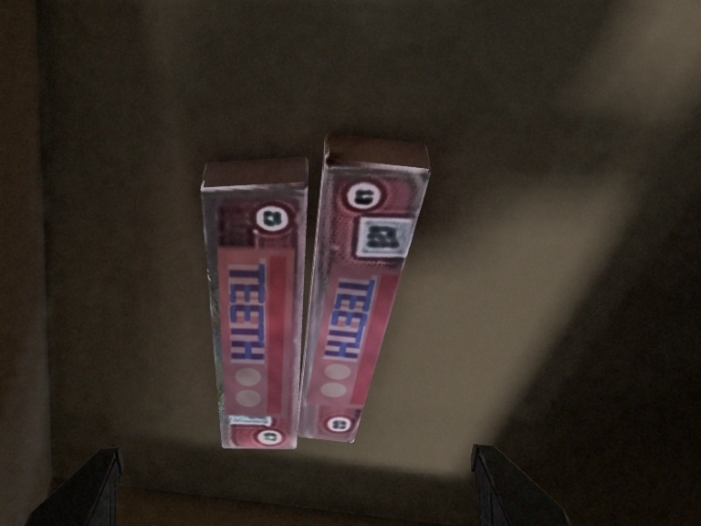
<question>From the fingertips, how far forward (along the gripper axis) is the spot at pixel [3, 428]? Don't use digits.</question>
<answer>Two centimetres.</answer>
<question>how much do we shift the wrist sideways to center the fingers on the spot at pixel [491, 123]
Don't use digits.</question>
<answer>Right: four centimetres.</answer>
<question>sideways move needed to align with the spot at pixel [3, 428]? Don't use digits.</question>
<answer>Left: five centimetres.</answer>
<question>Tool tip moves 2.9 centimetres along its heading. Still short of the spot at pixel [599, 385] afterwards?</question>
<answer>Yes.</answer>
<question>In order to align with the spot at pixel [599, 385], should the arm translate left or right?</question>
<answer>Right.</answer>
